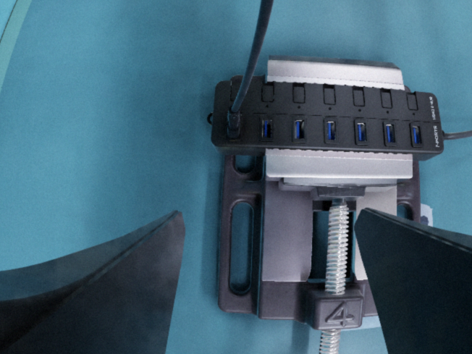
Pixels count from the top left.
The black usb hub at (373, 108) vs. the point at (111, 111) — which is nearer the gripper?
black usb hub at (373, 108)
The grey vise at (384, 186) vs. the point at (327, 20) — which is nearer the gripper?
grey vise at (384, 186)
